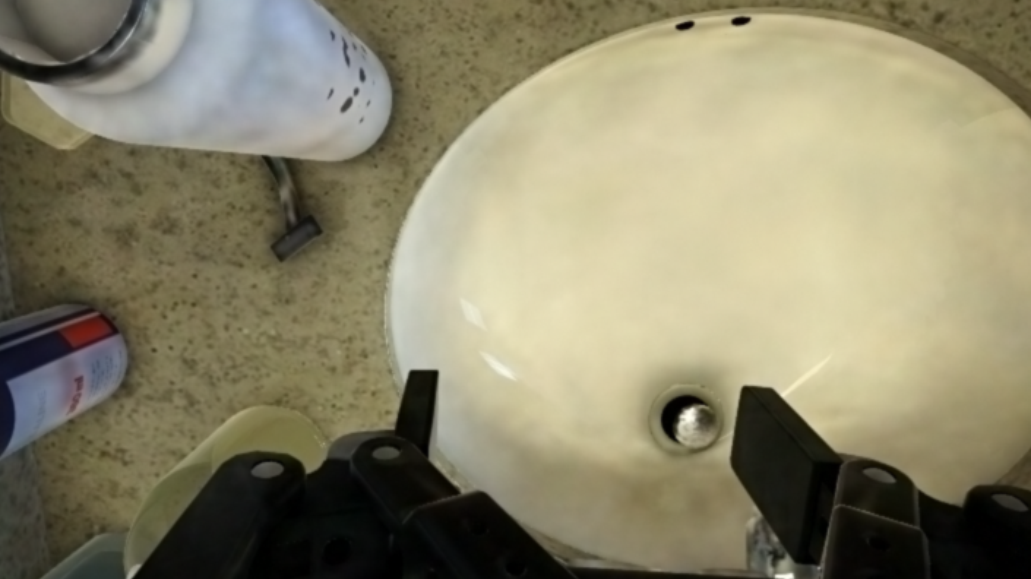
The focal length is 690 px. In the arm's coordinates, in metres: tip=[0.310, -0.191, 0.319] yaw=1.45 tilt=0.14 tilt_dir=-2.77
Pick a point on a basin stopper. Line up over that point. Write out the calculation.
Basin stopper: pixel (693, 433)
Going straight down, the gripper lands at: (534, 253)
Gap right in the picture ≈ 0.140 m
Gap up in the picture ≈ -0.140 m
Picture right, in the arm's axes = (cos(yaw), sin(yaw)) = (cos(1.45), sin(1.45)) = (0.121, 0.993)
Picture up, in the arm's axes = (-sin(yaw), cos(yaw)) = (-0.993, 0.121)
Move = gap right · picture right + gap up · picture up = 0.140 · (0.121, 0.993) + (-0.140) · (-0.993, 0.121) = (0.156, 0.122) m
New position = tip + move = (0.310, -0.191) + (0.156, 0.122) = (0.466, -0.069) m
Distance to move = √(0.156² + 0.122²) = 0.198 m
Lined up before the move (within 0.02 m)? 0.198 ≥ 0.02, so no
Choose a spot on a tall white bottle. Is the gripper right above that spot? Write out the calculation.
Tall white bottle: pixel (312, 70)
Going straight down, the gripper lands at: (534, 253)
Gap right in the picture ≈ -0.092 m
Gap up in the picture ≈ 0.088 m
Picture right, in the arm's axes = (cos(yaw), sin(yaw)) = (cos(1.45), sin(1.45)) = (0.121, 0.993)
Picture up, in the arm's axes = (-sin(yaw), cos(yaw)) = (-0.993, 0.121)
Move = gap right · picture right + gap up · picture up = -0.092 · (0.121, 0.993) + 0.088 · (-0.993, 0.121) = (-0.099, -0.081) m
New position = tip + move = (0.310, -0.191) + (-0.099, -0.081) = (0.211, -0.272) m
Distance to move = √((-0.099)² + (-0.081)²) = 0.128 m
Lined up (within 0.02 m)? 0.128 ≥ 0.02, so no
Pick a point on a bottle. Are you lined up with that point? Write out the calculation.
Bottle: pixel (34, 386)
Going straight down, the gripper lands at: (534, 253)
Gap right in the picture ≈ -0.250 m
Gap up in the picture ≈ -0.061 m
Picture right, in the arm's axes = (cos(yaw), sin(yaw)) = (cos(1.45), sin(1.45)) = (0.121, 0.993)
Picture up, in the arm's axes = (-sin(yaw), cos(yaw)) = (-0.993, 0.121)
Move = gap right · picture right + gap up · picture up = -0.250 · (0.121, 0.993) + (-0.061) · (-0.993, 0.121) = (0.030, -0.256) m
New position = tip + move = (0.310, -0.191) + (0.030, -0.256) = (0.340, -0.447) m
Distance to move = √(0.030² + (-0.256)²) = 0.258 m
Lined up (within 0.02 m)? 0.258 ≥ 0.02, so no
